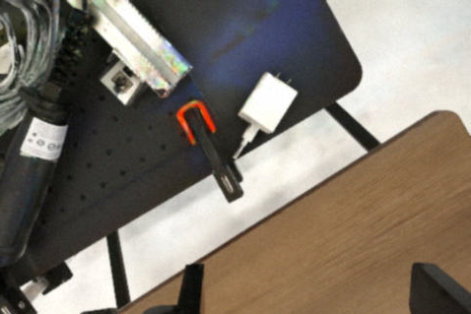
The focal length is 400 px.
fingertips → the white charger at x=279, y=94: 25 centimetres
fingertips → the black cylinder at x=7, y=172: 30 centimetres
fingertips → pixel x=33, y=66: 34 centimetres
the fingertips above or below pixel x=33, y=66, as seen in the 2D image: below
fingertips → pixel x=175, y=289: 32 centimetres
